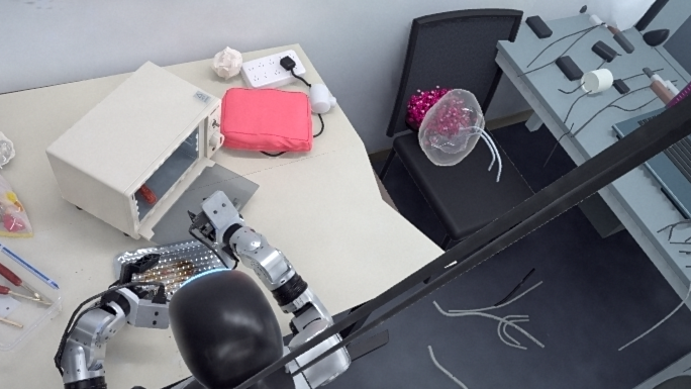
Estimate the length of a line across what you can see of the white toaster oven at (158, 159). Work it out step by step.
Physical span ≈ 32.9 cm
Edge pixels: (109, 224), (209, 94)
Span in the image = √((209 − 109)² + (224 − 94)²) = 164 px
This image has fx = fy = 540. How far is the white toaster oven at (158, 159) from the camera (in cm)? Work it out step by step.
Depth = focal length × physical span ÷ span in the image = 540 × 32.9 ÷ 164 = 108.3 cm
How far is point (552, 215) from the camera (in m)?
0.218
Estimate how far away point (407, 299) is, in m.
0.351
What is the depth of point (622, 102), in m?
1.891
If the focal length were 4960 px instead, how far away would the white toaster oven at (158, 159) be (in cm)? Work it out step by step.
Depth = focal length × physical span ÷ span in the image = 4960 × 32.9 ÷ 164 = 995.0 cm
